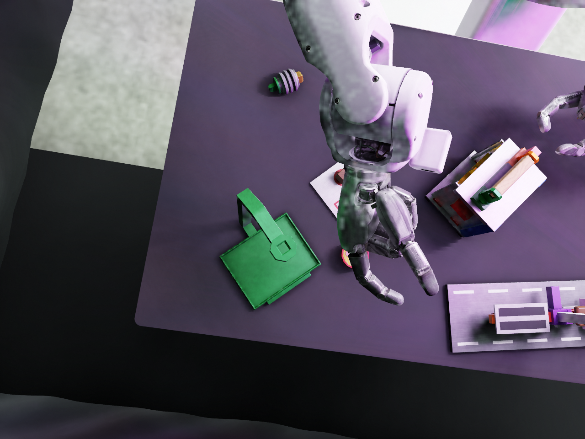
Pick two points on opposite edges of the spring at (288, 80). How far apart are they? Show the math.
Real size ≈ 6.1 cm
Edge pixels: (268, 88), (302, 76)
Size in pixels = √((302 - 268)² + (88 - 76)²) = 36 px
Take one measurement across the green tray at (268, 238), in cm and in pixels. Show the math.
Real size ≈ 13.4 cm
Edge pixels: (226, 267), (293, 222)
Size in pixels = √((293 - 226)² + (267 - 222)²) = 81 px
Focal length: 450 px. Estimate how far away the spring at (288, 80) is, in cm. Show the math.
Depth = focal length × real size / size in pixels = 450 × 6.1 / 36 = 76.2 cm
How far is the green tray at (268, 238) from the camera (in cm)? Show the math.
Depth = focal length × real size / size in pixels = 450 × 13.4 / 81 = 74.4 cm
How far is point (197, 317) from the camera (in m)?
0.713
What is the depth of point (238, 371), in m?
1.432
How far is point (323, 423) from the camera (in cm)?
143.6
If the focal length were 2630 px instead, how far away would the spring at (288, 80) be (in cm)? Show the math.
Depth = focal length × real size / size in pixels = 2630 × 6.1 / 36 = 445.6 cm
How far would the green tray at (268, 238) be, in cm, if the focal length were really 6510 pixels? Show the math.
Depth = focal length × real size / size in pixels = 6510 × 13.4 / 81 = 1077.0 cm
